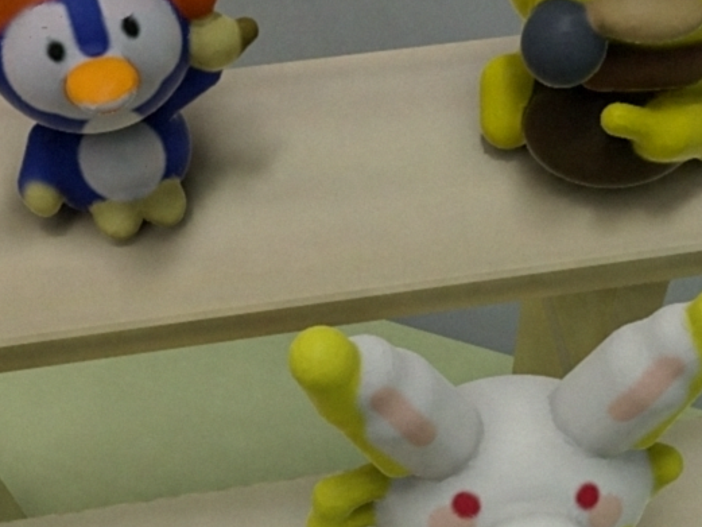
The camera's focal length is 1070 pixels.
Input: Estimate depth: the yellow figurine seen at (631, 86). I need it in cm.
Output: 15.0 centimetres
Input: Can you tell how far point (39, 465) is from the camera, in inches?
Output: 12.2 inches
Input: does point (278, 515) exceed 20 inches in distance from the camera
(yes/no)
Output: no
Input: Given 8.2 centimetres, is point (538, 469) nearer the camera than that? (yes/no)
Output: no
